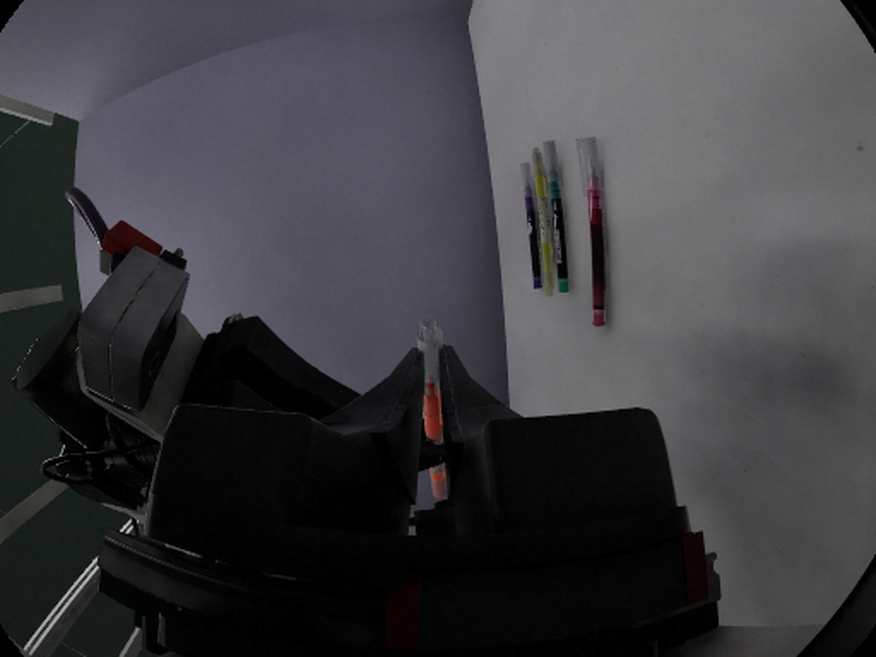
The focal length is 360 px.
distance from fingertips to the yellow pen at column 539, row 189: 10.2 in
